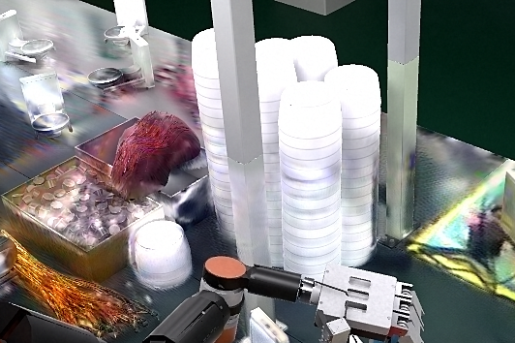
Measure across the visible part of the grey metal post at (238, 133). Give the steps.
Physical size: about 5.8 cm
Edges: (224, 135), (261, 132)
Size in the image = sqrt((261 - 224)^2 + (135 - 132)^2) = 37 px
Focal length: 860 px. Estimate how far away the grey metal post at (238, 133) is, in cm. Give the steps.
Distance = focal length * physical size / size in the image = 860 * 5.8 / 37 = 134.8 cm
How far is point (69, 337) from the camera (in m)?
1.044
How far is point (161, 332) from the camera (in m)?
1.201
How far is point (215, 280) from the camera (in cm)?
131.8
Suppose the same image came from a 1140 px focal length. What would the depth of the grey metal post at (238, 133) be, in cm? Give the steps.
Distance = focal length * physical size / size in the image = 1140 * 5.8 / 37 = 178.7 cm
